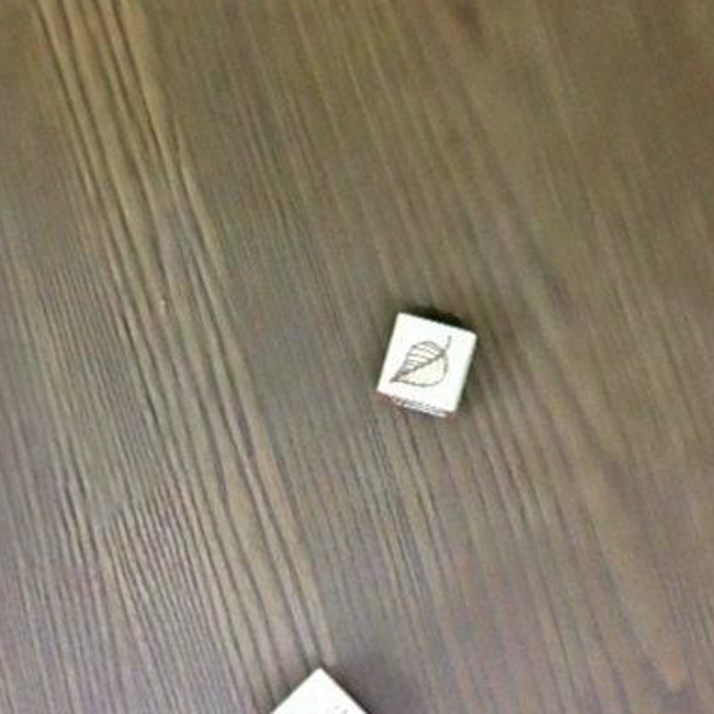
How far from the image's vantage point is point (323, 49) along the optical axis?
67.71 inches

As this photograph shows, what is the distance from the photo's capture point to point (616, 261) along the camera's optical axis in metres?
1.71

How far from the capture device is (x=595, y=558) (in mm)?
1698

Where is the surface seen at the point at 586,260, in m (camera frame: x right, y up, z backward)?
(0.085, 0.036, -1.710)

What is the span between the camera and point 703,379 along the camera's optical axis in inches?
67.11

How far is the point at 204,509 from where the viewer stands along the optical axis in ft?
5.58

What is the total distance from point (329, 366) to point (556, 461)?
91mm

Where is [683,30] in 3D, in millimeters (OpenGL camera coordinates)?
(122, 122, -1718)

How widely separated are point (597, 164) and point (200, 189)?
148mm

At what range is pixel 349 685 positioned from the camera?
1695mm

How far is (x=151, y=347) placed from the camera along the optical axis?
5.607 feet

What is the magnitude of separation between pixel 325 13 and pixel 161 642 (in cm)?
24.2

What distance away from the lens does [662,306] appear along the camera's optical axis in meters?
1.71

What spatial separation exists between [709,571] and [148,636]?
20.8 cm
